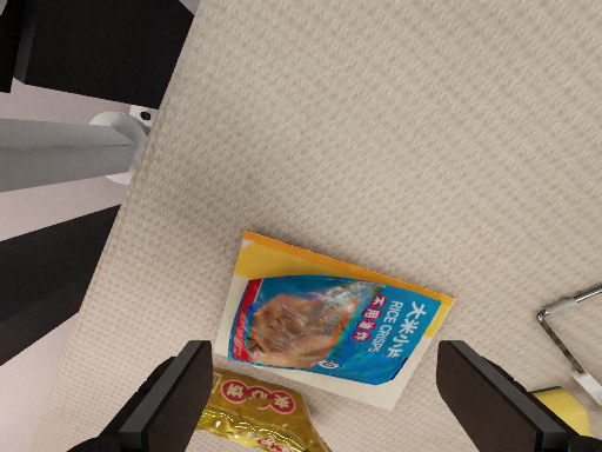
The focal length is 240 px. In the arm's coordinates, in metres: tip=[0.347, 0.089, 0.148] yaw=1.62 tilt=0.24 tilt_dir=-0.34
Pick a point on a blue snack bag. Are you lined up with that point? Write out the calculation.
Blue snack bag: pixel (360, 314)
Going straight down, the gripper lands at: (323, 231)
Gap right in the image ≈ 0.035 m
Gap up in the image ≈ -0.070 m
Image right, in the arm's axes = (cos(yaw), sin(yaw)) = (cos(1.62), sin(1.62)) = (-0.049, 0.999)
Image up, in the arm's axes = (-sin(yaw), cos(yaw)) = (-0.999, -0.049)
Move = gap right × image right + gap up × image up = 0.035 × (-0.049, 0.999) + (-0.070) × (-0.999, -0.049) = (0.068, 0.038) m
New position = tip + move = (0.347, 0.089) + (0.068, 0.038) = (0.415, 0.127) m
Distance to move = √(0.068² + 0.038²) = 0.078 m
Lined up (within 0.02 m)? 0.078 ≥ 0.02, so no
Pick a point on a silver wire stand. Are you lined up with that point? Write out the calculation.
Silver wire stand: pixel (563, 303)
Going straight down, the gripper lands at: (323, 231)
Gap right in the image ≈ 0.222 m
Gap up in the image ≈ -0.062 m
Image right, in the arm's axes = (cos(yaw), sin(yaw)) = (cos(1.62), sin(1.62)) = (-0.049, 0.999)
Image up, in the arm's axes = (-sin(yaw), cos(yaw)) = (-0.999, -0.049)
Move = gap right × image right + gap up × image up = 0.222 × (-0.049, 0.999) + (-0.062) × (-0.999, -0.049) = (0.051, 0.225) m
New position = tip + move = (0.347, 0.089) + (0.051, 0.225) = (0.398, 0.314) m
Distance to move = √(0.051² + 0.225²) = 0.231 m
Lined up (within 0.02 m)? 0.231 ≥ 0.02, so no
